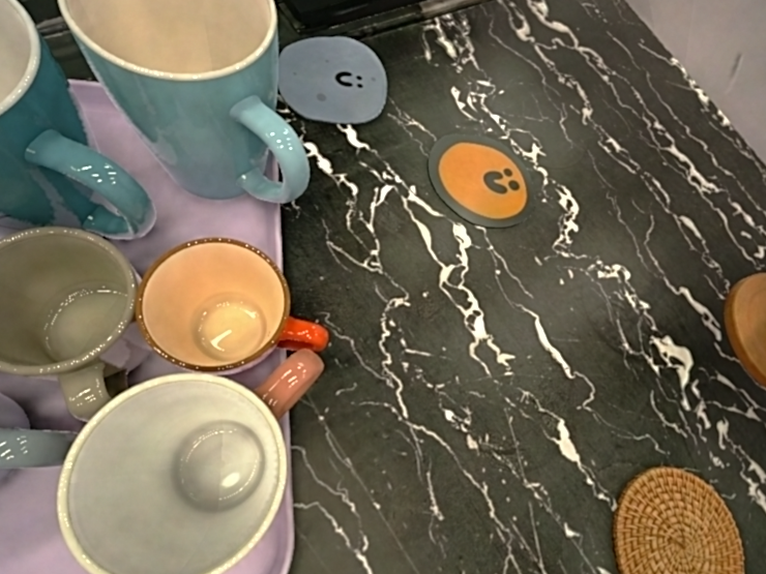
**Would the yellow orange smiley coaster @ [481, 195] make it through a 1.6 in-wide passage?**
no

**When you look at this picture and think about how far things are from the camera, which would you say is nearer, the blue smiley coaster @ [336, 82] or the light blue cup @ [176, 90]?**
the light blue cup

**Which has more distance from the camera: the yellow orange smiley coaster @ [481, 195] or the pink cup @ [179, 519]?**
the yellow orange smiley coaster

